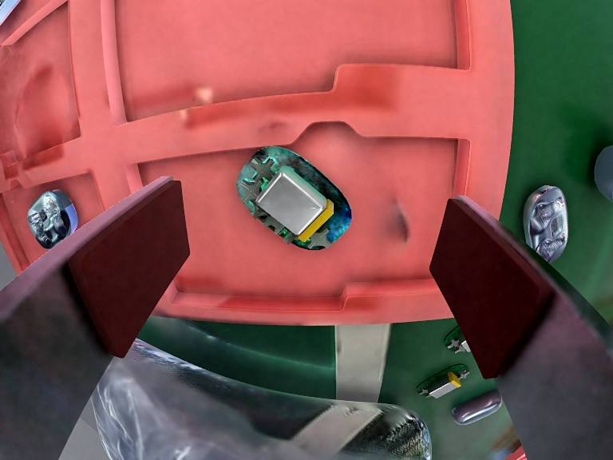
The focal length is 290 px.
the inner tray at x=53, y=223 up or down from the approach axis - Down
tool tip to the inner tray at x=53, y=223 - 0.177 m
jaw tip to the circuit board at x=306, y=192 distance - 0.038 m
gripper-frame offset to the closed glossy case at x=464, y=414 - Right 0.173 m; down 0.258 m; forward 0.060 m
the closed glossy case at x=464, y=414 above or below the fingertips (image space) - Below
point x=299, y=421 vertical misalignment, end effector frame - Down 0.150 m
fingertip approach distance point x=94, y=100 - 0.043 m
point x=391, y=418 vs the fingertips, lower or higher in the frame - Lower
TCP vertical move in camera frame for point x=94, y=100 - Up
